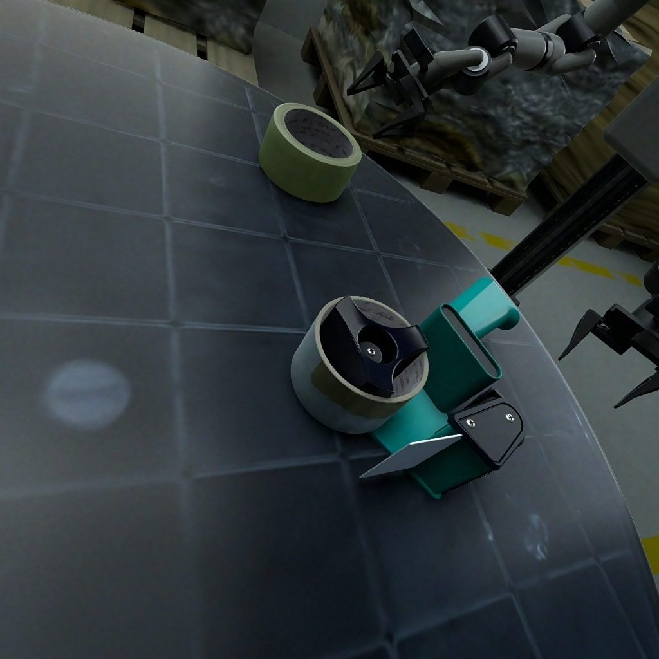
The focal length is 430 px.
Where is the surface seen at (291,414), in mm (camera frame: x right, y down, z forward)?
(-26, 57, 293)

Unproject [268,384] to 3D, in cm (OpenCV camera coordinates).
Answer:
(-4.2, 3.8, 29.9)

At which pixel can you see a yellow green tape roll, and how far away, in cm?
[321, 161], 40.8 cm

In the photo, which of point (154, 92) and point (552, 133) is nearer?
point (154, 92)

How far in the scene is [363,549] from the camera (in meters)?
0.262

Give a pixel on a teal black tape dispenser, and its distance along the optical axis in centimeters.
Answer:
(452, 358), 32.8 centimeters

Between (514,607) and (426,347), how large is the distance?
0.589 feet

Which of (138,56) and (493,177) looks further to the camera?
(493,177)

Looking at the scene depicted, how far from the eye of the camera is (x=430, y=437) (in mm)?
290

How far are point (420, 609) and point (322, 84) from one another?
232.7 centimetres

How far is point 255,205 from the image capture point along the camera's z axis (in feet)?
1.323

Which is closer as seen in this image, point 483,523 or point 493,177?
point 483,523

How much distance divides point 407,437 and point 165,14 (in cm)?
196.8

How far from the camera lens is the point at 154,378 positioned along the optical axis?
26.5cm

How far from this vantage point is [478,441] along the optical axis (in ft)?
0.859

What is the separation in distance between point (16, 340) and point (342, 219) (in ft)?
1.008

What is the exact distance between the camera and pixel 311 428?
0.294m

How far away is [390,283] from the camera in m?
0.426

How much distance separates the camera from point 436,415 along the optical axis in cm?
34.6
